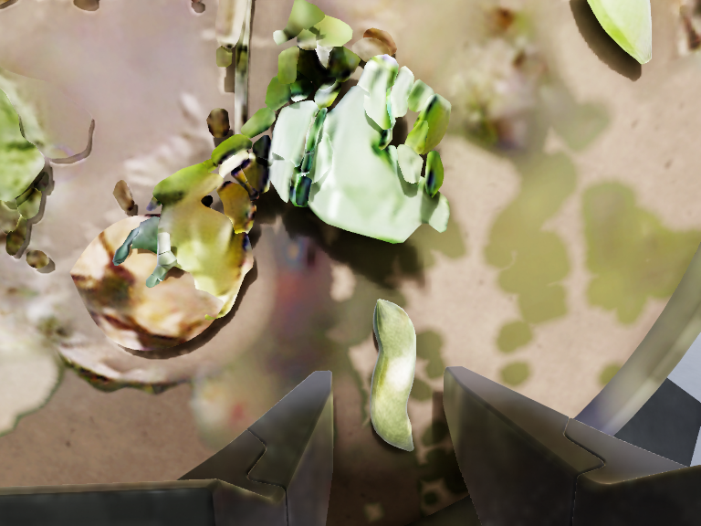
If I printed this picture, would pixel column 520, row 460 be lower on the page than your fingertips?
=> yes
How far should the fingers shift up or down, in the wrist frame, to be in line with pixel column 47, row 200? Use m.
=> up 0.044
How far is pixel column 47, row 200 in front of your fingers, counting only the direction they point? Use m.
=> 0.013
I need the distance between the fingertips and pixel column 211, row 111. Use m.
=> 0.075
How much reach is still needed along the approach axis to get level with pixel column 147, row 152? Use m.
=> 0.012
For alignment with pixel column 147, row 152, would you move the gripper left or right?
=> left
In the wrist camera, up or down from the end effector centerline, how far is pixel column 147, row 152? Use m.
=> up 0.054
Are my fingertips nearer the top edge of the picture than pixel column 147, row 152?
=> no
